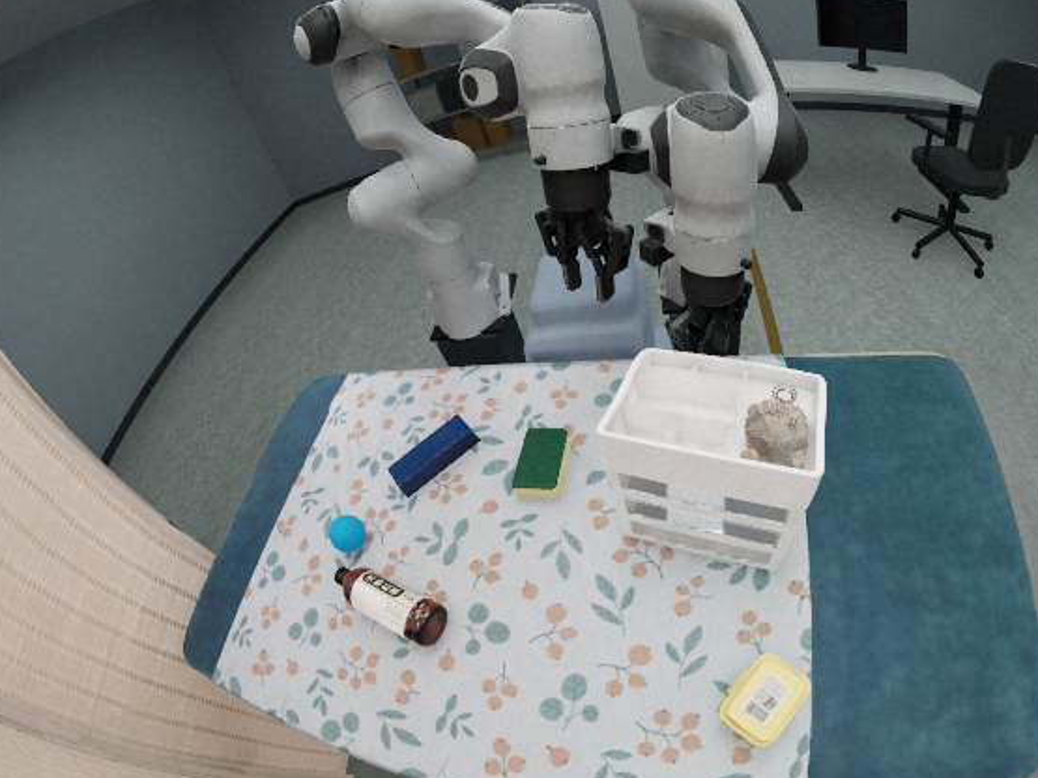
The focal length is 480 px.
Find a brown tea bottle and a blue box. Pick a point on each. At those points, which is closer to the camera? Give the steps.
Brown tea bottle: pixel (356, 584), depth ≈ 59.8 cm
Blue box: pixel (457, 431), depth ≈ 78.3 cm
Compare the depths: 59.8 < 78.3
Answer: brown tea bottle
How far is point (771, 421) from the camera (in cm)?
42.4
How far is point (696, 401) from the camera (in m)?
0.507
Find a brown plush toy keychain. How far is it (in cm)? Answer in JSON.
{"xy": [773, 438], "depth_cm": 42.0}
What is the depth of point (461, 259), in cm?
88.6
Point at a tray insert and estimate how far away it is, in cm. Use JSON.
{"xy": [696, 427], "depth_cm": 46.7}
